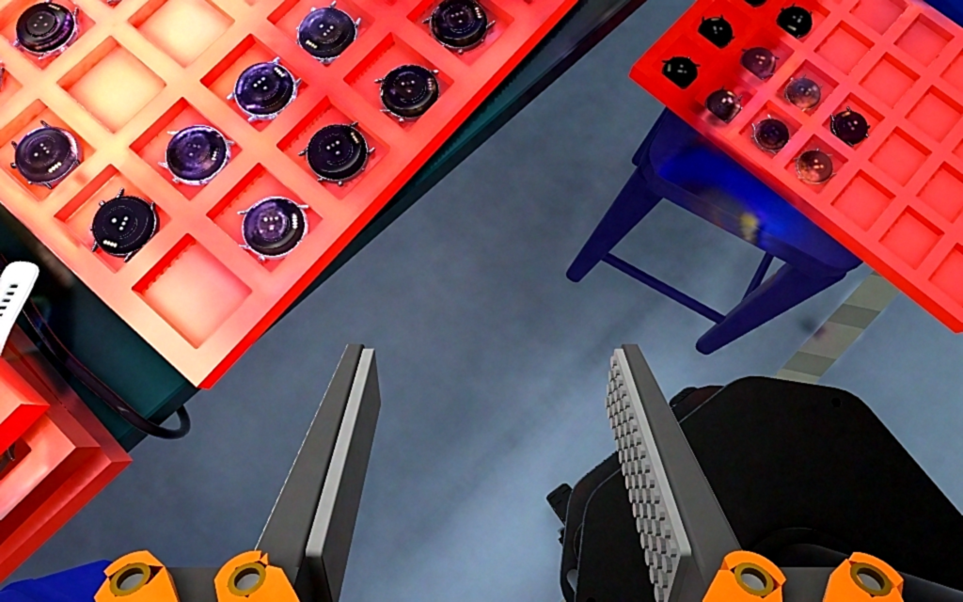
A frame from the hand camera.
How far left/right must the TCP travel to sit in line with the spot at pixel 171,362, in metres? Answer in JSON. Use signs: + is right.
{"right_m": -0.204}
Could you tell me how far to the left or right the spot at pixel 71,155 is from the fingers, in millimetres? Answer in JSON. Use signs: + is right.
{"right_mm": -291}
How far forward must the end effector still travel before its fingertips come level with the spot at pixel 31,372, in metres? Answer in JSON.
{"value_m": 0.161}
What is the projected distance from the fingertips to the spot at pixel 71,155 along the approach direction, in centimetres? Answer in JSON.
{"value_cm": 27.0}
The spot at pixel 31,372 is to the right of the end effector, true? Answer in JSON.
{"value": false}
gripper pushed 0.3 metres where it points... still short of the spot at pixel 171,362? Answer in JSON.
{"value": false}
